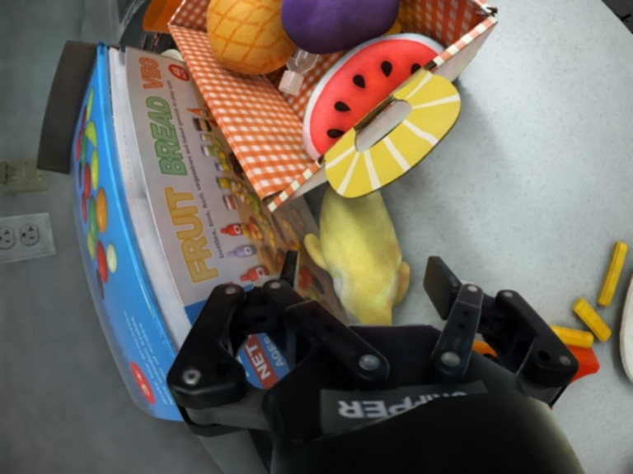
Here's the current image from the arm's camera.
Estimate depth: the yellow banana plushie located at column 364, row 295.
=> 197 mm.
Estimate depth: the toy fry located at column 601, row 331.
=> 143 mm.
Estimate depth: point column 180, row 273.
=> 144 mm.
